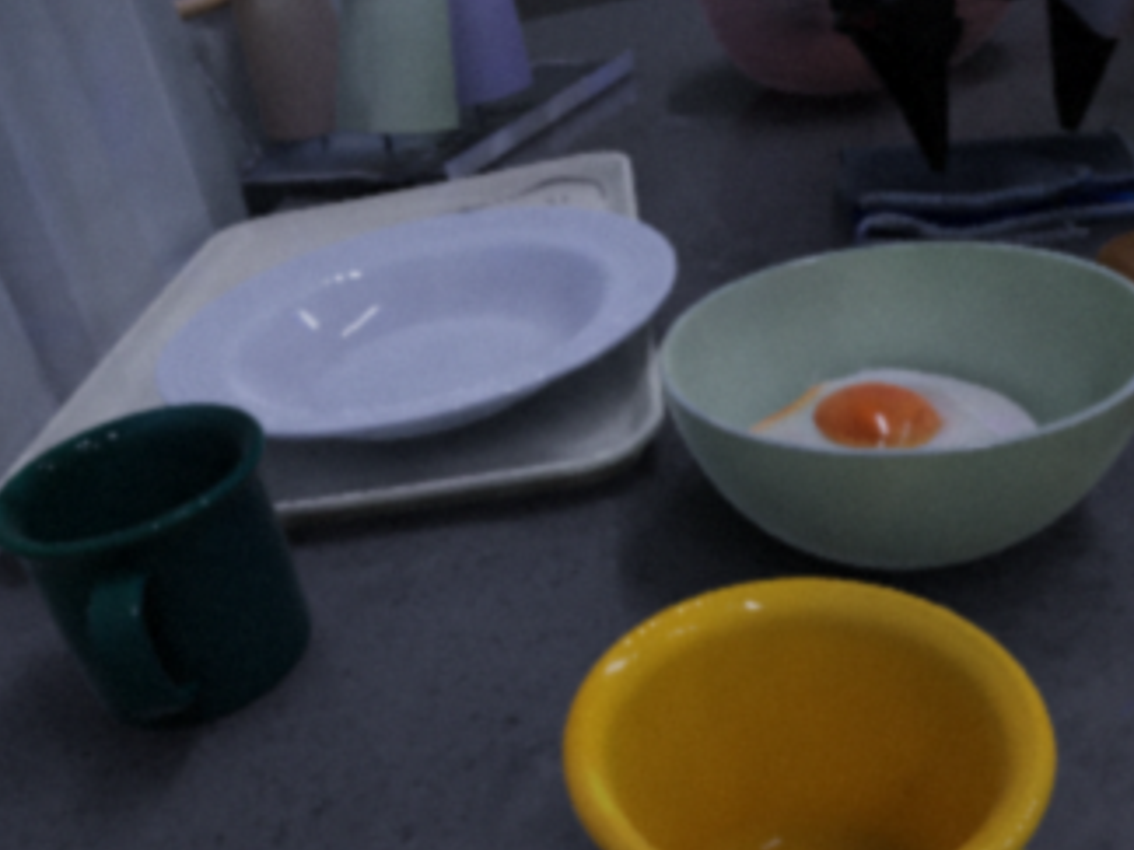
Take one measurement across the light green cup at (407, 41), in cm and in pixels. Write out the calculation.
Actual size: about 7.3 cm
Edge pixels: (340, 41), (451, 41)
Apparent size = 451 - 340 = 111 px
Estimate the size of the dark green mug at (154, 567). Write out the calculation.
Actual size: about 9.9 cm
Edge pixels: (106, 423), (206, 724)
Apparent size = sqrt((206 - 106)^2 + (724 - 423)^2) = 317 px
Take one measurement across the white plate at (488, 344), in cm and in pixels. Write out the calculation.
Actual size: about 21.6 cm
Edge pixels: (157, 393), (675, 264)
Apparent size = sqrt((675 - 157)^2 + (393 - 264)^2) = 534 px
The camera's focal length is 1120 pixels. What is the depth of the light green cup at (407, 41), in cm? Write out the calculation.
Depth = focal length * actual size / apparent size = 1120 * 7.3 / 111 = 73.7 cm
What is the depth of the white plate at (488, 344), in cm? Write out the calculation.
Depth = focal length * actual size / apparent size = 1120 * 21.6 / 534 = 45.3 cm
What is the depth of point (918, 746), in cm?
21.7
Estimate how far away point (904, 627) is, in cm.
20.6
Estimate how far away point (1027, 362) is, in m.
0.359
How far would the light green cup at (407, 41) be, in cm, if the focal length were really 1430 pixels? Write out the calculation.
Depth = focal length * actual size / apparent size = 1430 * 7.3 / 111 = 94.0 cm
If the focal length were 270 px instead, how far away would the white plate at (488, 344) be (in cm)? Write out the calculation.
Depth = focal length * actual size / apparent size = 270 * 21.6 / 534 = 10.9 cm
